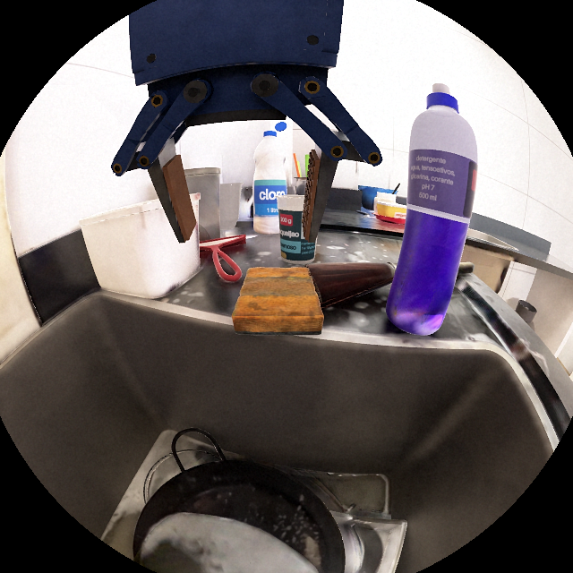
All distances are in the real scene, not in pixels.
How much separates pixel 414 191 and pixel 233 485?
483 millimetres

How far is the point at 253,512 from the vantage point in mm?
214

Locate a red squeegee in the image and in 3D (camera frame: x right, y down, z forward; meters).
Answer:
(212,247), at (-0.124, -0.065, 0.346)

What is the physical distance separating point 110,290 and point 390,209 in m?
0.75

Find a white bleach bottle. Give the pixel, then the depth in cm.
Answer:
[267, 210], 46.1 cm

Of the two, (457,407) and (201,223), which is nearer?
(457,407)

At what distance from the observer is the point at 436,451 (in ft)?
0.58

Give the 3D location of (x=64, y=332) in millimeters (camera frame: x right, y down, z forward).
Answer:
(-286, 59, 168)

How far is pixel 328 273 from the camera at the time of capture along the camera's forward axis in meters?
0.23

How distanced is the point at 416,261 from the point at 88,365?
41.0 centimetres

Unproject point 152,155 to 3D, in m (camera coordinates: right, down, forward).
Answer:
(-0.064, -0.063, 0.077)

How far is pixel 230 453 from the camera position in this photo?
333mm

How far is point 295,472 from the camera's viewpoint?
0.31m

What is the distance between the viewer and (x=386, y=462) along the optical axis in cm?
24.8

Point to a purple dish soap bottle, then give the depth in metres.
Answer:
(440, 207), 0.118 metres

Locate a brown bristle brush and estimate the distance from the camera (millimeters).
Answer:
(352, 278), 216 millimeters

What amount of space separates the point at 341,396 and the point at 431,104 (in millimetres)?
270

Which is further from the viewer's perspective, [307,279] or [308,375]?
[307,279]

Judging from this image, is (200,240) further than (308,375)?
Yes

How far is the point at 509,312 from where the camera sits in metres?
0.16

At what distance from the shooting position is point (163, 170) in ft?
0.29
